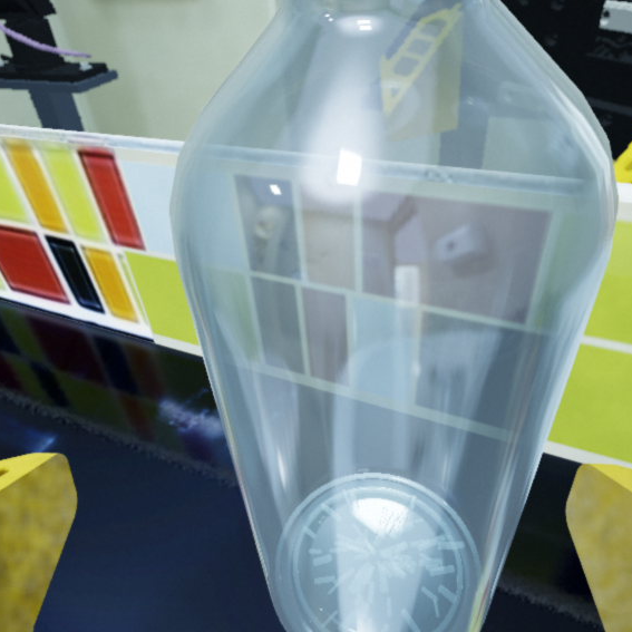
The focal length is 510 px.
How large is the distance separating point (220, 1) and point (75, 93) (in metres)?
0.068

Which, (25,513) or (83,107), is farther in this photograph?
(83,107)

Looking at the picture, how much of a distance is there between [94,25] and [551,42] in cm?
12.6

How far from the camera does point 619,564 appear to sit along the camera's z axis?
8.2 cm

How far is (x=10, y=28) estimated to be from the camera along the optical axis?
0.537 ft

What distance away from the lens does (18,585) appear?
0.263ft

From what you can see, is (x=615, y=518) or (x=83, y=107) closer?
(x=615, y=518)

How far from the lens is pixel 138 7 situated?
0.141m

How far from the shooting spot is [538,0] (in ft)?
0.342

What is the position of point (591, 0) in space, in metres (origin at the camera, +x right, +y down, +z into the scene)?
(0.054, -0.062, 0.101)

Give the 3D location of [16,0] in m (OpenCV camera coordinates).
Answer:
(-0.093, -0.098, 0.156)

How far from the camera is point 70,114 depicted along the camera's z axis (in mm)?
175

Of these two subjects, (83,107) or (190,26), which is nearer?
(190,26)

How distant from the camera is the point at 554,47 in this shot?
10.8cm

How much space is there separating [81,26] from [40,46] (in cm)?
2.1

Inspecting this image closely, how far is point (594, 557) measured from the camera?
8.8cm

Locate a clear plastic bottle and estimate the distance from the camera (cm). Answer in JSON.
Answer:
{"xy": [376, 321], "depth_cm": 5.4}

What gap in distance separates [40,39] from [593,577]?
0.671ft
